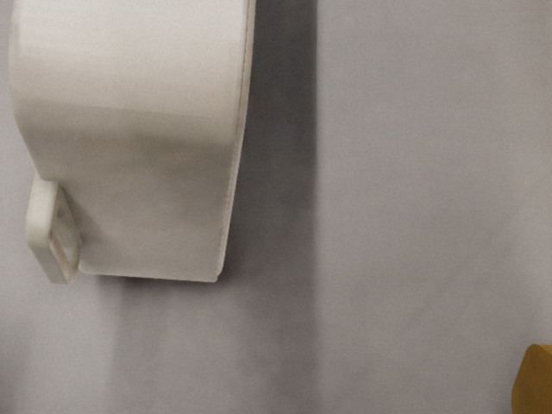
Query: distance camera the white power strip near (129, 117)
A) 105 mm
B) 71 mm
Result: B)
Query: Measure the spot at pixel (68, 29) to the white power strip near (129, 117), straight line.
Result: 12 mm.
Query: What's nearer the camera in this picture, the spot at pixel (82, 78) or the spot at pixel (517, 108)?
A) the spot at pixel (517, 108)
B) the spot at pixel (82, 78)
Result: B)
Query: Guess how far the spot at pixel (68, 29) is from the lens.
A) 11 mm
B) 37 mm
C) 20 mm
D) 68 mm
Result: D)
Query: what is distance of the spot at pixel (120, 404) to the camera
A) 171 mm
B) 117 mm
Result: B)
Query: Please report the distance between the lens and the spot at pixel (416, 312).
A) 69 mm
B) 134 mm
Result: B)
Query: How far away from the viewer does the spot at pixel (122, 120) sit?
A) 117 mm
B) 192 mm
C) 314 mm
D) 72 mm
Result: D)
